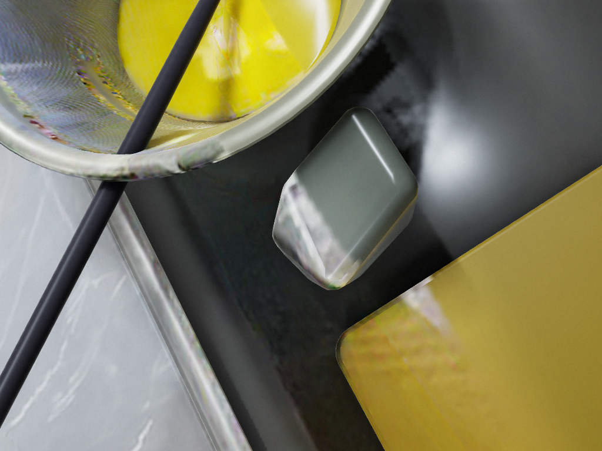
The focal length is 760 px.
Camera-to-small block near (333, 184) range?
227 millimeters
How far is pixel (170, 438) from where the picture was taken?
272 millimeters
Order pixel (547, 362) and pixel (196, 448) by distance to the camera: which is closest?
pixel (547, 362)
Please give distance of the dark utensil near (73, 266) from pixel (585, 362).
154 millimeters
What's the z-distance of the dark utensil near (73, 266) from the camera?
219 millimeters
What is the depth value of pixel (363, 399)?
245 millimeters
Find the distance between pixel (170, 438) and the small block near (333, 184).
114 millimeters
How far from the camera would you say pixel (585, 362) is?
228 millimeters
